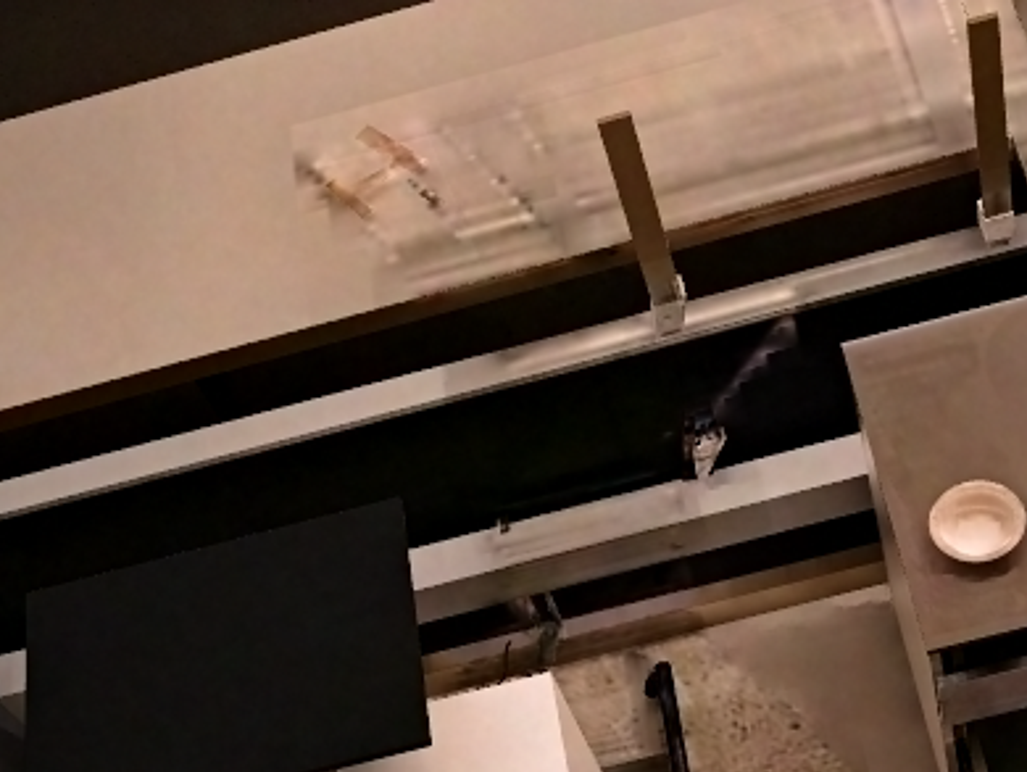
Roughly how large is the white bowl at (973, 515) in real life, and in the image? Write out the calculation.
Actual size ≈ 14.9 cm
Opposite edges: (930, 521), (1026, 521)
Size in pixels = 1026 − 930 = 96 px
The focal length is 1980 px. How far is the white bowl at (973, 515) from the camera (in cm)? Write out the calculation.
Distance from the camera = focal length × actual size ÷ size in pixels = 1980 × 14.9 ÷ 96 = 307.3 cm
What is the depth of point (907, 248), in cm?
354.4
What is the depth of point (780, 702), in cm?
405.0
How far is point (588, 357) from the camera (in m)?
3.556
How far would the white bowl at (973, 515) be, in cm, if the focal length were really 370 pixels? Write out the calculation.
Distance from the camera = focal length × actual size ÷ size in pixels = 370 × 14.9 ÷ 96 = 57.4 cm
